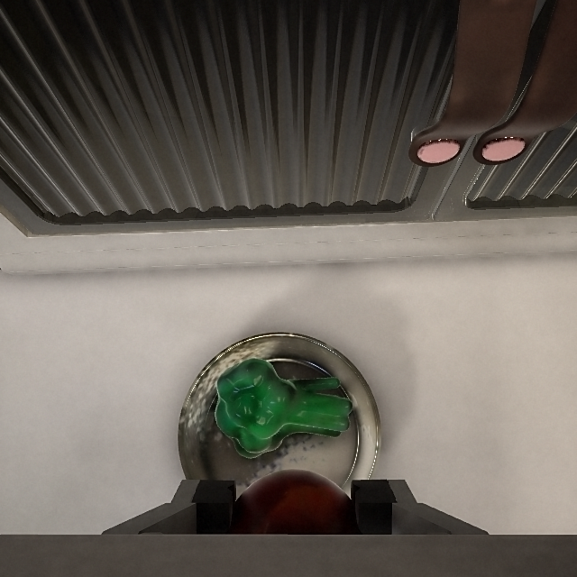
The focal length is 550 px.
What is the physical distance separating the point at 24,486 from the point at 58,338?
0.076 m

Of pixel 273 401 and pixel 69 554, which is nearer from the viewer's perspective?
pixel 69 554

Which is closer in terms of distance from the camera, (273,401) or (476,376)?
(273,401)

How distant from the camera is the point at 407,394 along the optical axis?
28.6 centimetres

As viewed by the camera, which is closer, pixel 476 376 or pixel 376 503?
pixel 376 503

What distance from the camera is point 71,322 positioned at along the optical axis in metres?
0.301

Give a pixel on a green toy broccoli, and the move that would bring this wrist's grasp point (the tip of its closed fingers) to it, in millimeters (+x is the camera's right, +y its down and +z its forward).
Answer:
[245, 401], offset (-20, -12, 80)

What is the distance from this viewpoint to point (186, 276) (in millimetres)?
310

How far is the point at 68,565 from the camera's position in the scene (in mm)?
91

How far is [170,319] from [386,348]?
11.8 cm

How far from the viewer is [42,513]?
269 millimetres

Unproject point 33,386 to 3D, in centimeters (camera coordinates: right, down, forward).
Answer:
(-13.5, 5.2, 29.0)

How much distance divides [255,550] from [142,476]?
0.197 m

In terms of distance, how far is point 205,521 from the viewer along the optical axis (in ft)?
0.442

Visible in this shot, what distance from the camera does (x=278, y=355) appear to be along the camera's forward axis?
0.289 m

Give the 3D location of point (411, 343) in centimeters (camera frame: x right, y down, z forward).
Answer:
(6.6, 2.9, 29.5)

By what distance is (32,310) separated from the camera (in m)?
0.304
